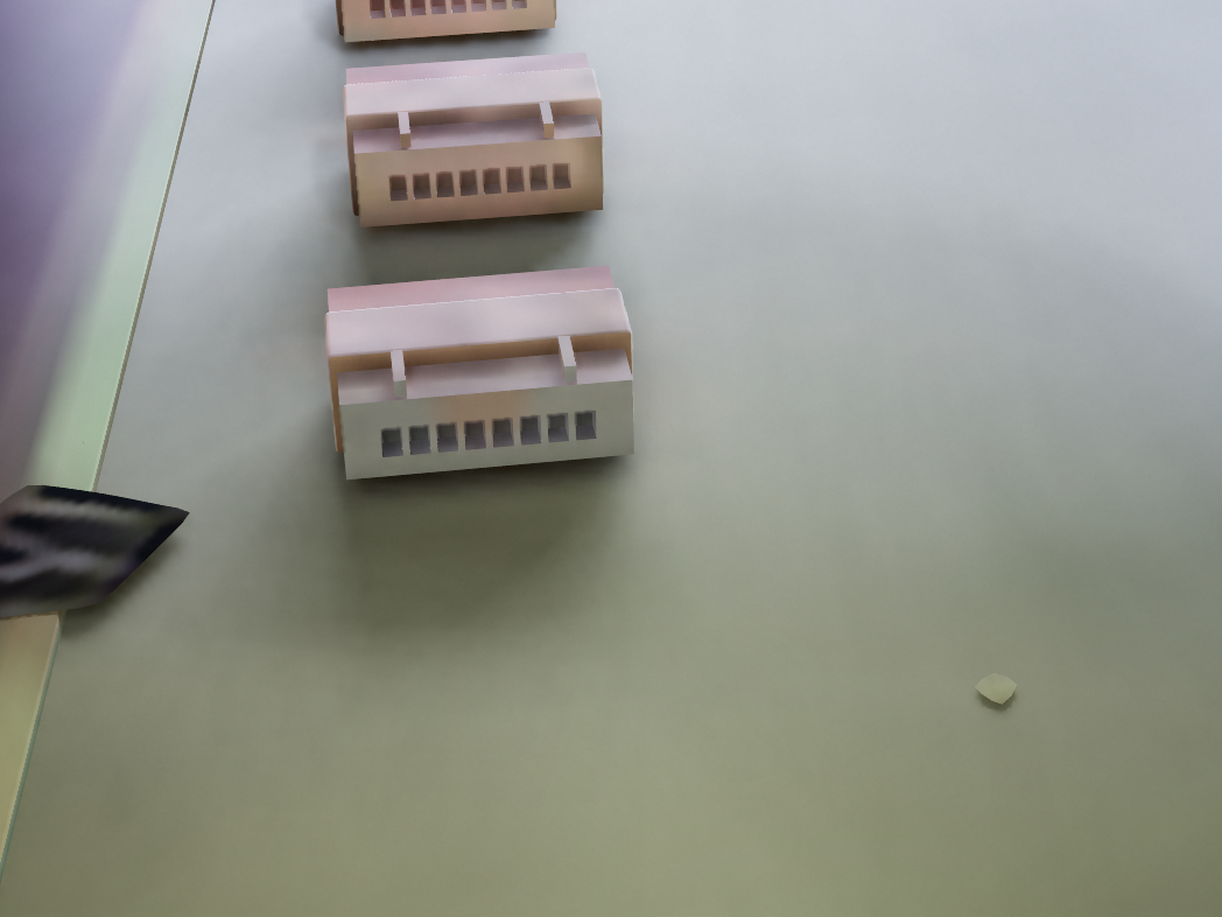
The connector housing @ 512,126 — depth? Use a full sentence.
The camera sees the connector housing @ 512,126 at a depth of 29.7 cm.
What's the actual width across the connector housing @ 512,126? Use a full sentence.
In reality, the connector housing @ 512,126 is 3.0 cm wide.
